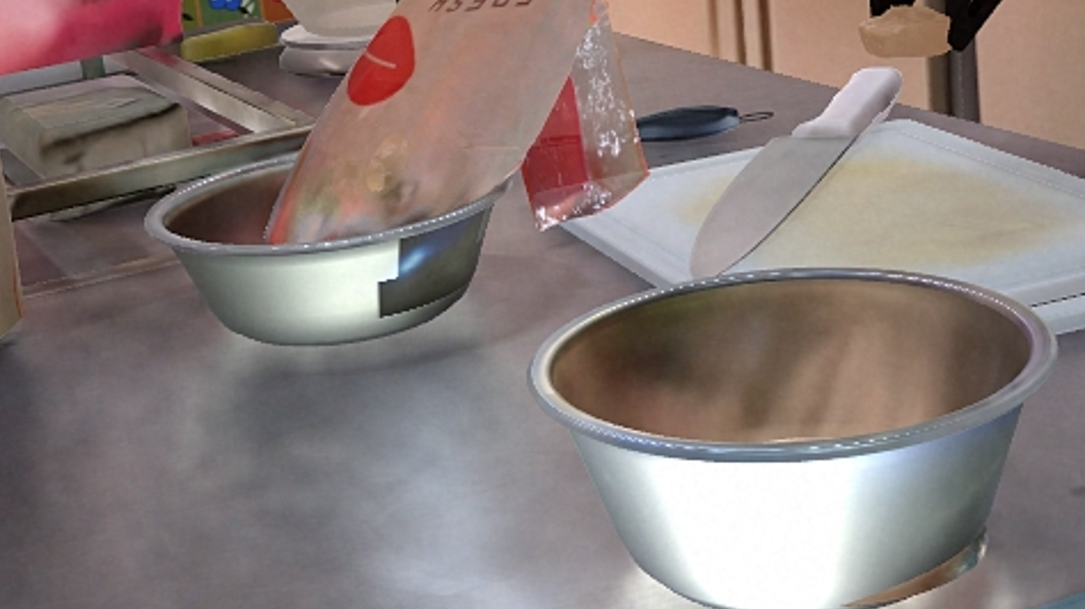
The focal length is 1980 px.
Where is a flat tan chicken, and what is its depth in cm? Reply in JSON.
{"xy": [907, 35], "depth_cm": 89.6}
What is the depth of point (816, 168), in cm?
111.4
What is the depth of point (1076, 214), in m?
0.99
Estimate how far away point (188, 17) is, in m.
1.85
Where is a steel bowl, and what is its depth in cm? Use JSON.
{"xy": [779, 527], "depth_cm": 61.8}
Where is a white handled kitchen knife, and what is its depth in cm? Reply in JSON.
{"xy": [761, 202], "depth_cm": 106.7}
